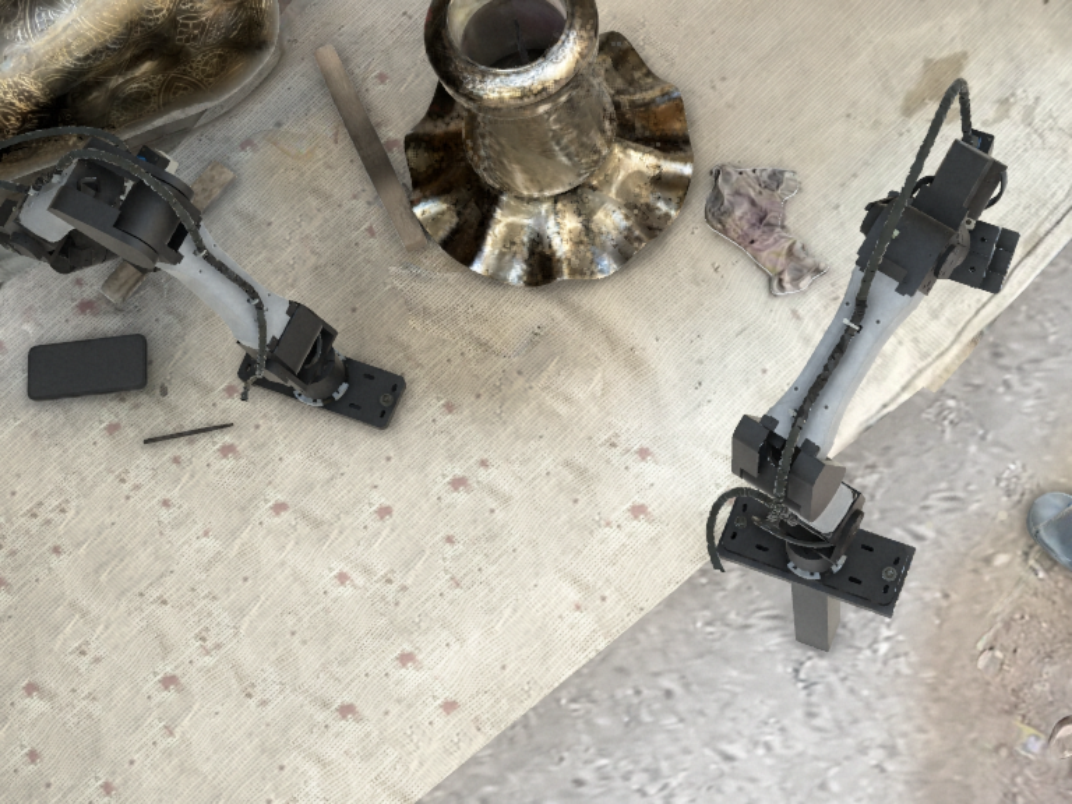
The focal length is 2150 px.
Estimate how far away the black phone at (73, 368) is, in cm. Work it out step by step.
True span ≈ 15.1 cm
Edge pixels: (27, 374), (147, 360)
Apparent span = √((147 − 27)² + (374 − 360)²) = 121 px
Depth = focal length × true span / apparent span = 2150 × 15.1 / 121 = 268.3 cm
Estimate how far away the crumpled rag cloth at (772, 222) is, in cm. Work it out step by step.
True span ≈ 19.0 cm
Edge pixels: (716, 164), (822, 273)
Apparent span = √((822 − 716)² + (273 − 164)²) = 152 px
Depth = focal length × true span / apparent span = 2150 × 19.0 / 152 = 268.8 cm
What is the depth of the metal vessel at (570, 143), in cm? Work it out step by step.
True span ≈ 35.3 cm
Edge pixels: (403, 143), (690, 143)
Apparent span = 690 − 403 = 287 px
Depth = focal length × true span / apparent span = 2150 × 35.3 / 287 = 264.4 cm
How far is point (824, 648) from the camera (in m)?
2.731
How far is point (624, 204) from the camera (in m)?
2.569
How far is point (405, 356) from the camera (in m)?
2.585
